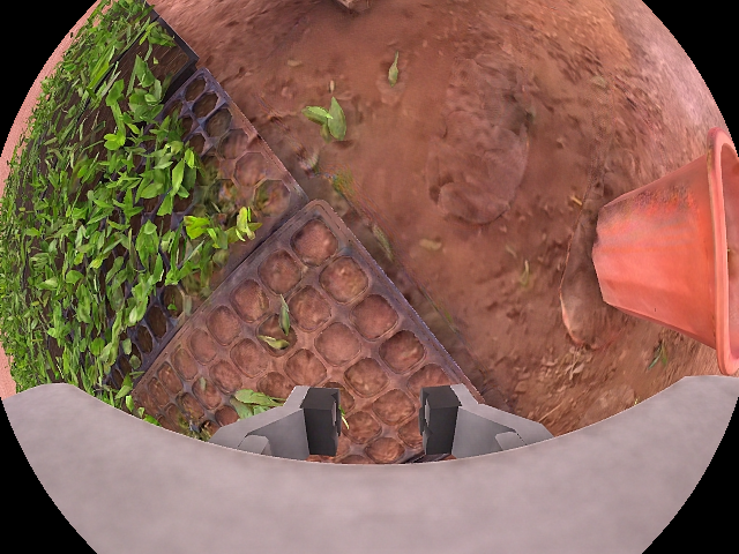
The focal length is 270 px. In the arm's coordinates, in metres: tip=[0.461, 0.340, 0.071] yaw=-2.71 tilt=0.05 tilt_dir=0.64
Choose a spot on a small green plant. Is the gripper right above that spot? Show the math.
Small green plant: at (338, 128)
Spot straight below the gripper: (386, 315)
Offset right in the image ≈ -0.049 m
Offset up in the image ≈ 0.197 m
Image right, in the arm's axes = (cos(yaw), sin(yaw)) = (cos(-2.71), sin(-2.71)) = (-0.908, -0.418)
Image up, in the arm's axes = (-sin(yaw), cos(yaw)) = (0.418, -0.908)
Move = offset right * image right + offset up * image up = -0.049 * (-0.908, -0.418) + 0.197 * (0.418, -0.908) = (0.127, -0.158) m
Goal = tip + move = (0.461, 0.340) + (0.127, -0.158) = (0.588, 0.182) m
Length of the move = sqrt(0.127^2 + (-0.158)^2) = 0.203 m
Lined up (within 0.02 m)? 0.203 >= 0.02, so no
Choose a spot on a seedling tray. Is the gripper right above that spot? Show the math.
Seedling tray: at (201, 143)
Spot straight below the gripper: (386, 315)
Offset right in the image ≈ -0.208 m
Offset up in the image ≈ 0.192 m
Image right, in the arm's axes = (cos(yaw), sin(yaw)) = (cos(-2.71), sin(-2.71)) = (-0.908, -0.418)
Image up, in the arm's axes = (-sin(yaw), cos(yaw)) = (0.418, -0.908)
Move = offset right * image right + offset up * image up = -0.208 * (-0.908, -0.418) + 0.192 * (0.418, -0.908) = (0.269, -0.087) m
Goal = tip + move = (0.461, 0.340) + (0.269, -0.087) = (0.730, 0.253) m
Length of the move = sqrt(0.269^2 + (-0.087)^2) = 0.283 m
Lined up (within 0.02 m)? 0.283 >= 0.02, so no
